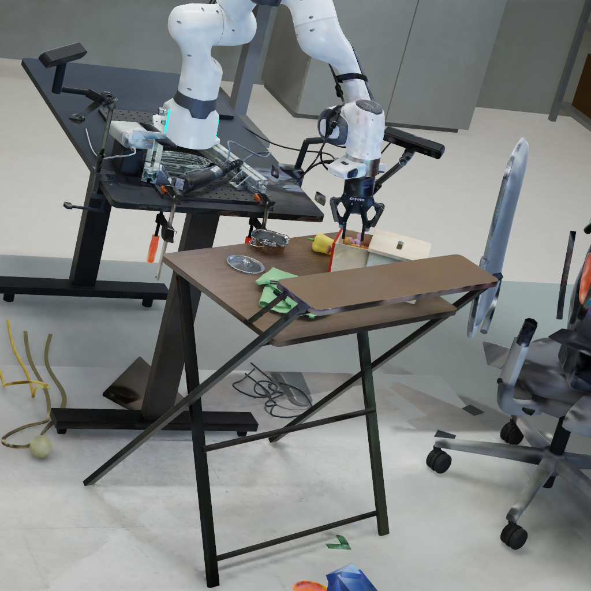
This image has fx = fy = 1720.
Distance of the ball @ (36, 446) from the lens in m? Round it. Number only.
4.6
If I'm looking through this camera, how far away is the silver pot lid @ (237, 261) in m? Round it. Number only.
4.3
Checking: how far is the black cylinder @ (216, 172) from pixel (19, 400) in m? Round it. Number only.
0.9
